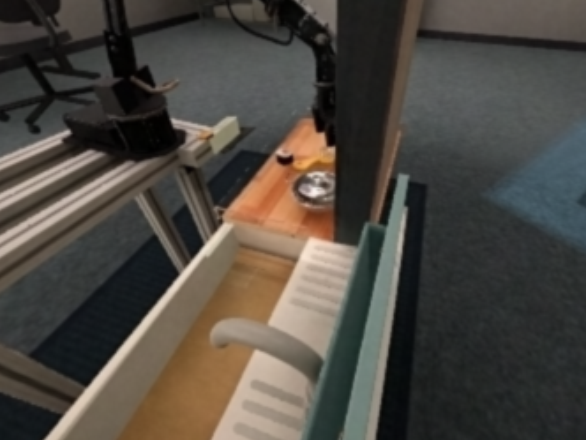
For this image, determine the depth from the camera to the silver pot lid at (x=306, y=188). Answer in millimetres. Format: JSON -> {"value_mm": 450}
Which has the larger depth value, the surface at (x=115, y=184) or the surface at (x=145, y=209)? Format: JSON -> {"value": "surface at (x=145, y=209)"}
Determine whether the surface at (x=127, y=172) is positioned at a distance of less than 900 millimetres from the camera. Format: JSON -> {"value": true}
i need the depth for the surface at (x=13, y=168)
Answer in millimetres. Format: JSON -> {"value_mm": 552}
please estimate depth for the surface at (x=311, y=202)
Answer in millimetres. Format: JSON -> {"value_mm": 436}
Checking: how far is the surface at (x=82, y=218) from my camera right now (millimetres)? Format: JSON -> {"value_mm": 461}
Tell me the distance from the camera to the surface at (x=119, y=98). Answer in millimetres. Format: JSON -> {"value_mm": 462}
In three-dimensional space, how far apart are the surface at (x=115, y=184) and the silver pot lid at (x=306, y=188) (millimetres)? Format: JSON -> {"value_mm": 305}
